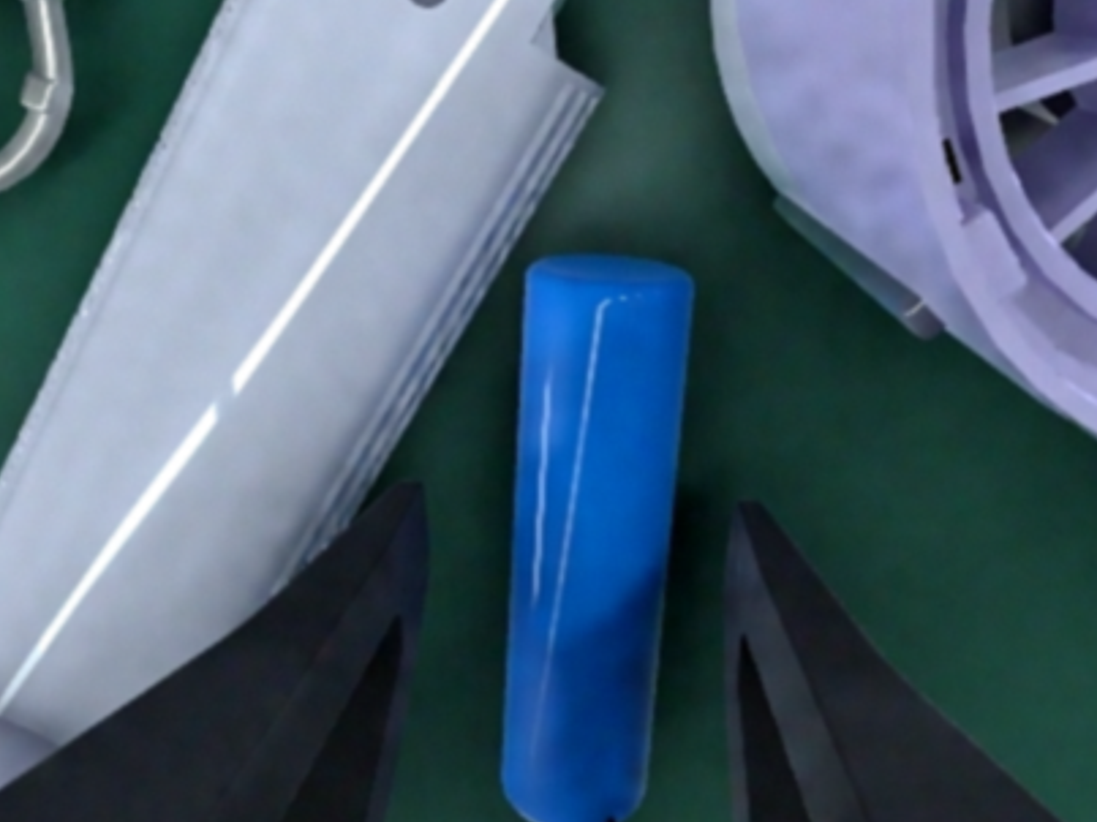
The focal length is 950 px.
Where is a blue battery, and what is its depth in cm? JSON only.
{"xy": [581, 317], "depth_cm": 9.7}
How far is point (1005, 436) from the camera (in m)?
0.119
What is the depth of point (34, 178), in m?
0.113
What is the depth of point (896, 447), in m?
0.120
